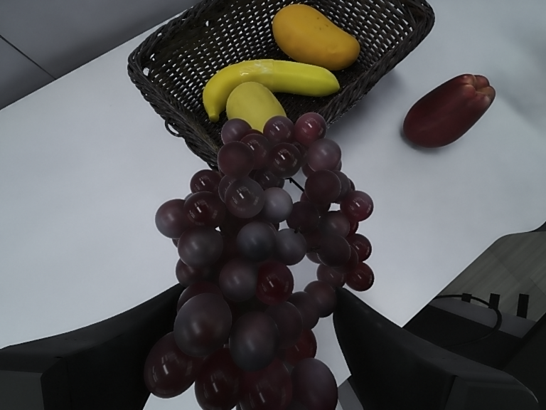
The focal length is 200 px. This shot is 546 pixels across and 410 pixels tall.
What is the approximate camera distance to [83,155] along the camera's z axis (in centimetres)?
28.2

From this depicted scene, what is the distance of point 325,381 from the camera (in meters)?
0.075

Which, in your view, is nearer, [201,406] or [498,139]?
[201,406]

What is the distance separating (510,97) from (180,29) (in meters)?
0.464

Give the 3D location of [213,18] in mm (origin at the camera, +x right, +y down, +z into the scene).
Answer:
(-67, -210, 229)

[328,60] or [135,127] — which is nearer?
[328,60]

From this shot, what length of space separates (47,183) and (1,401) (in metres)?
0.350

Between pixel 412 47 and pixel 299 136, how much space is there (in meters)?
0.197

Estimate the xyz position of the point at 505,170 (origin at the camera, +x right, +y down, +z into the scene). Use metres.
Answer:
(0.322, -0.048, 0.280)

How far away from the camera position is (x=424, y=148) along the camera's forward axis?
11.29 inches

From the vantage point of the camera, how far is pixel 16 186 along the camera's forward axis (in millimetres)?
273

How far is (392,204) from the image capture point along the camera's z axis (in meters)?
0.270

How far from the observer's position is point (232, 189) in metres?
0.090

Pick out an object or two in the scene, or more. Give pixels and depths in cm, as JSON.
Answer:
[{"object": "yellow banana", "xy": [252, 72], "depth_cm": 24.8}, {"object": "orange yellow mango", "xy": [329, 53], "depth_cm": 26.1}]

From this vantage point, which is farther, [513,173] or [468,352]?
[468,352]

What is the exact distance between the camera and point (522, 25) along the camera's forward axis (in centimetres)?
33.3

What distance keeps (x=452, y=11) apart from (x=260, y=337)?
21.66 inches

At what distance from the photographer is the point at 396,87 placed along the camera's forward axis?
0.307m
